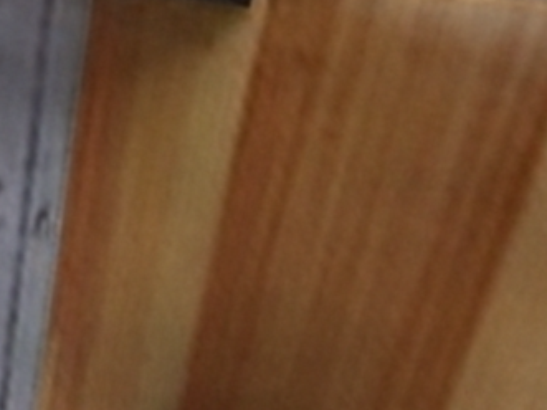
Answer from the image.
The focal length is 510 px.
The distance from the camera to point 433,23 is 0.106 m.
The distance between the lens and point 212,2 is 0.122 m.
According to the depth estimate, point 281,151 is 0.121 m from the camera.
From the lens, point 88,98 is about 0.140 m away.
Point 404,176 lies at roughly 0.112 m from the camera.
